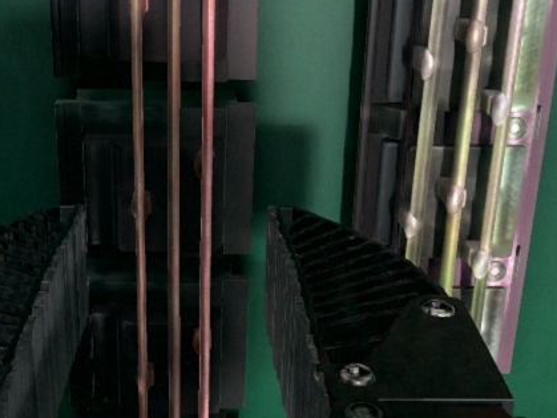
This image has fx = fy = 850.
further back: the point at <331, 44> or the point at <114, 28>: The point at <331, 44>
the point at <116, 252> camera range: 24 centimetres
the point at <173, 233> distance from the point at <331, 44>: 7 centimetres
Euclidean the point at <114, 28>–the point at <29, 152>: 6 centimetres
